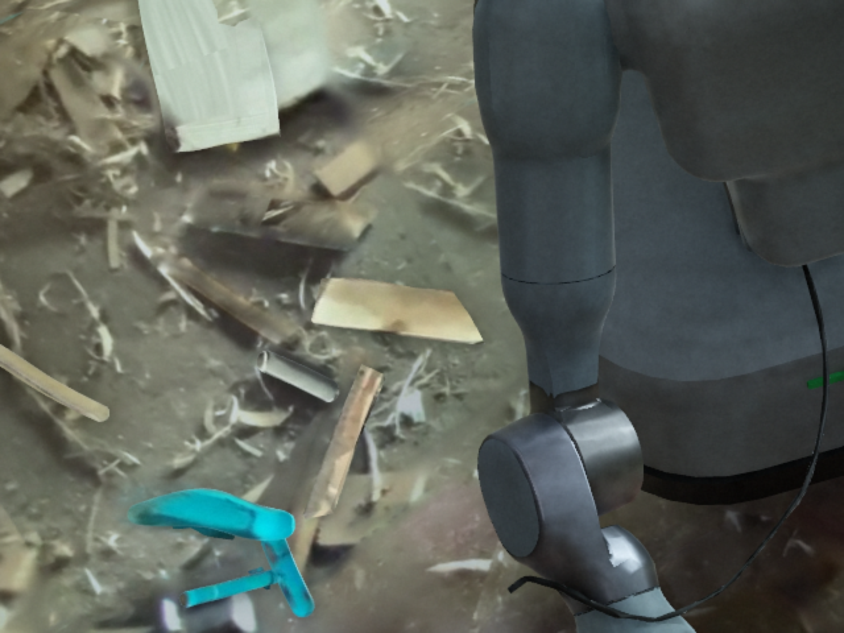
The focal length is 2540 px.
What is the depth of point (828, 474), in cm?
237.1
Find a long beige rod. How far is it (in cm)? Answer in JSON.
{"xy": [54, 392], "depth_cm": 269.4}
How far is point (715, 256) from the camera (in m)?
2.286
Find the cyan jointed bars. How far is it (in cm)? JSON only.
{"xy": [189, 505], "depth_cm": 254.8}
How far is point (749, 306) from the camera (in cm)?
225.4
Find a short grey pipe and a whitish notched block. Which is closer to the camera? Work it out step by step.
Short grey pipe: pixel (281, 363), depth ≈ 264.1 cm
Whitish notched block: pixel (189, 65), depth ≈ 291.3 cm
Compare the depths: 264.1 < 291.3
Answer: short grey pipe
